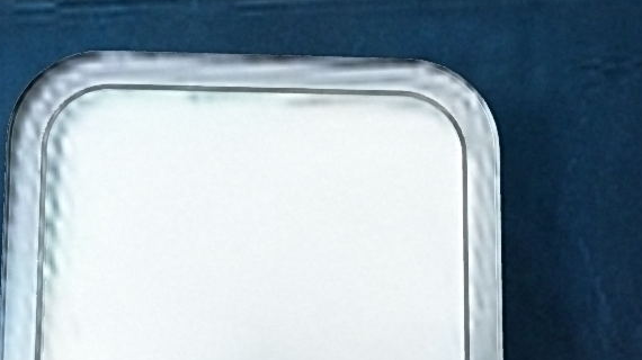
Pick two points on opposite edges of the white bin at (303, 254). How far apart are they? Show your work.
Actual size ≈ 13.8 cm
Edges: (0, 303), (502, 303)
Size in pixels = 502 − 0 = 502 px
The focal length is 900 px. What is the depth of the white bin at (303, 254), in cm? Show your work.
Distance from the camera = focal length × actual size / size in pixels = 900 × 13.8 / 502 = 24.7 cm
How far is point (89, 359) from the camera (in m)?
0.245
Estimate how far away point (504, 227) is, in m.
0.432
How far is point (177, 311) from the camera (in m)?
0.248
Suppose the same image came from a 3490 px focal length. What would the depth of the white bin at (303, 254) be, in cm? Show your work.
Distance from the camera = focal length × actual size / size in pixels = 3490 × 13.8 / 502 = 95.9 cm
